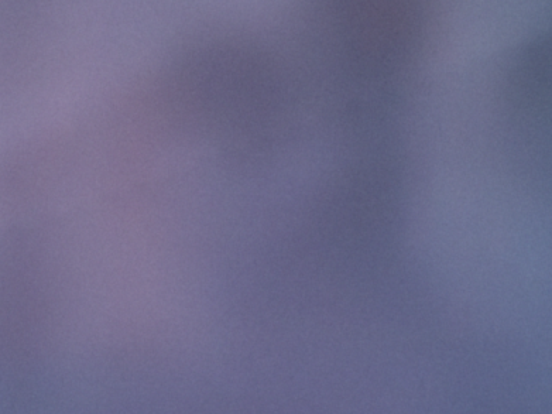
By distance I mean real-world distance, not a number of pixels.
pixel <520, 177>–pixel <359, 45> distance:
0.9 centimetres
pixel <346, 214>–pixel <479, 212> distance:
0.6 centimetres
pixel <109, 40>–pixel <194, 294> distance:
1.2 centimetres
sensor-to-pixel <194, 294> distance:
4.4 centimetres
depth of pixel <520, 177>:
4.4 centimetres
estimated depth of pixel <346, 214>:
4.4 centimetres
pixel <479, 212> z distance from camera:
4.4 centimetres
